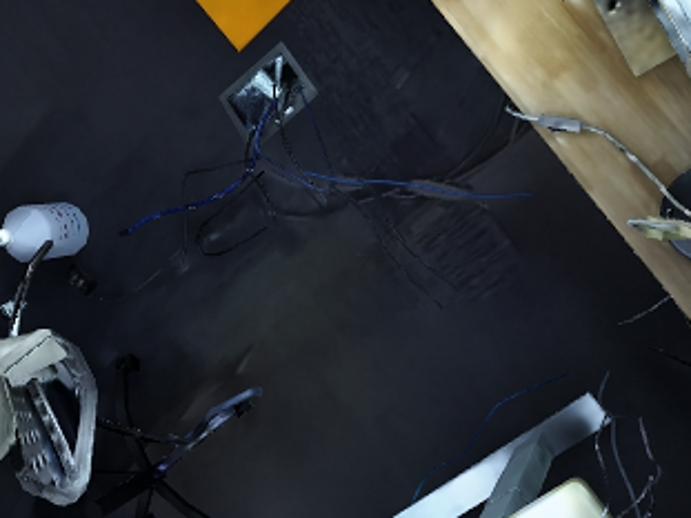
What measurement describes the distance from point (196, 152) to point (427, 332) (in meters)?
0.774

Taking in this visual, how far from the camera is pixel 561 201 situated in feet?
7.500

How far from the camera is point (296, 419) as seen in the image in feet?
8.392

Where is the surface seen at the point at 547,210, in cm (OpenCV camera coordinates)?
(46.7, -11.4, 229.8)

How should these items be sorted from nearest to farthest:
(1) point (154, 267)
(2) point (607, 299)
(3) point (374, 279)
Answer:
(2) point (607, 299), (3) point (374, 279), (1) point (154, 267)

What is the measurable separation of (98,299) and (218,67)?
74.3 cm

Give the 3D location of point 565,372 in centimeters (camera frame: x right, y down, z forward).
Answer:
(51.5, 26.7, 232.6)

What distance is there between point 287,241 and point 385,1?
64.5 centimetres

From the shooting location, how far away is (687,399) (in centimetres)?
224.8

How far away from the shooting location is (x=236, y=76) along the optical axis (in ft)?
8.216

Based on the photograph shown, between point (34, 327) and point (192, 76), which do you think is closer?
point (192, 76)

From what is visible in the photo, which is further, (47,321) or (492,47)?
(47,321)

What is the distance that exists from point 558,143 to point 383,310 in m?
0.981

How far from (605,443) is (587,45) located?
44.23 inches

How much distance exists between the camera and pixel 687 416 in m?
2.252

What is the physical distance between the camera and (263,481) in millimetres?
2609

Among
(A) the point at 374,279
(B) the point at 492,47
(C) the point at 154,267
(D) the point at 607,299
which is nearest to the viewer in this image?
(B) the point at 492,47

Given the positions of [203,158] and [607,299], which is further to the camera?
[203,158]

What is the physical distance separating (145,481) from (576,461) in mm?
1089

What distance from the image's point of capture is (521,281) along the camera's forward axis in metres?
2.335

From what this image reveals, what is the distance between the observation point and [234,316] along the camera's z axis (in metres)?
2.582

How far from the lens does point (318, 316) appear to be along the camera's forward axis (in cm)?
250.6

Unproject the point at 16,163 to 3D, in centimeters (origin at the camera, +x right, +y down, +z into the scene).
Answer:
(-95.6, -27.8, 274.9)
